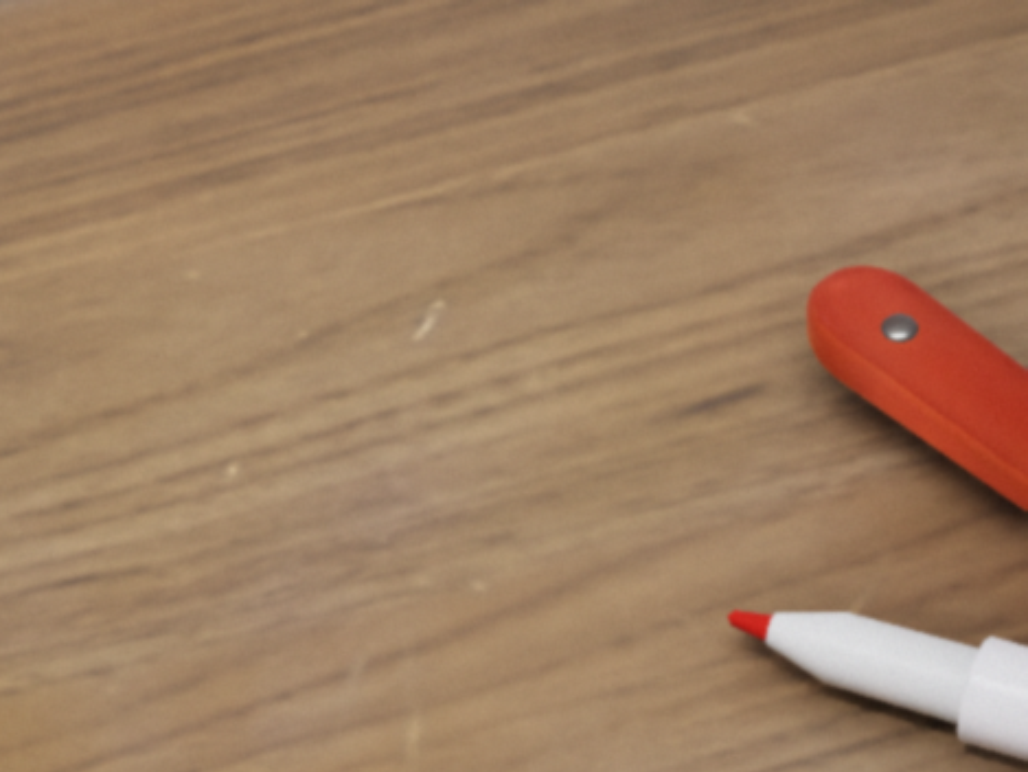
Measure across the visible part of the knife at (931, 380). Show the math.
True span ~ 1.8 cm
Edge pixels: (901, 425), (970, 326)
Apparent span = sqrt((970 - 901)**2 + (425 - 326)**2) = 121 px
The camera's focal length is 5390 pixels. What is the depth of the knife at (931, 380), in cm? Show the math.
Depth = focal length * true span / apparent span = 5390 * 1.8 / 121 = 80.2 cm
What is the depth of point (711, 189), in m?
0.865
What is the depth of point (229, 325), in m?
0.851
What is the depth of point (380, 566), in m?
0.815
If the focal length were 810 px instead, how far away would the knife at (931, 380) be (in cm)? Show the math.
Depth = focal length * true span / apparent span = 810 * 1.8 / 121 = 12.0 cm
